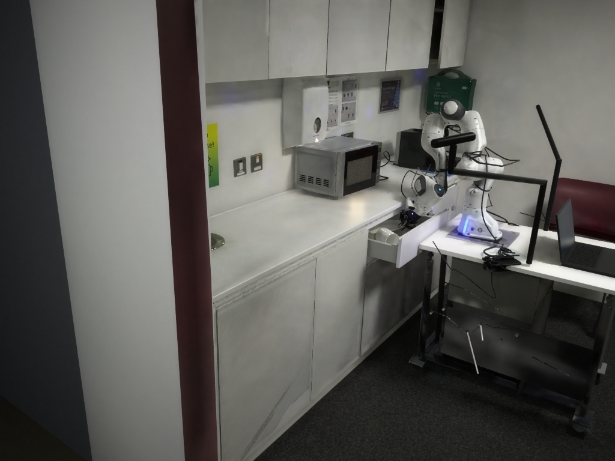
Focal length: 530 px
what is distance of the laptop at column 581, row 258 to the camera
2.44 meters.

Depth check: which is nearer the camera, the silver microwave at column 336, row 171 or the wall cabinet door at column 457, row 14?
The silver microwave.

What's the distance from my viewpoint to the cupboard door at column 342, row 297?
2.46 meters.

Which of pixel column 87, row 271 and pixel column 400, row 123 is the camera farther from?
Pixel column 400, row 123.

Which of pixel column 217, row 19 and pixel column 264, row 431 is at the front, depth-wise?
Pixel column 217, row 19.

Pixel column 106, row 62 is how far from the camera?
1.46 meters.

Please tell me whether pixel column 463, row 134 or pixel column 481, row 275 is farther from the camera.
Pixel column 481, row 275.

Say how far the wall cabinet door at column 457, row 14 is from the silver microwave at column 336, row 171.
1.59 meters.

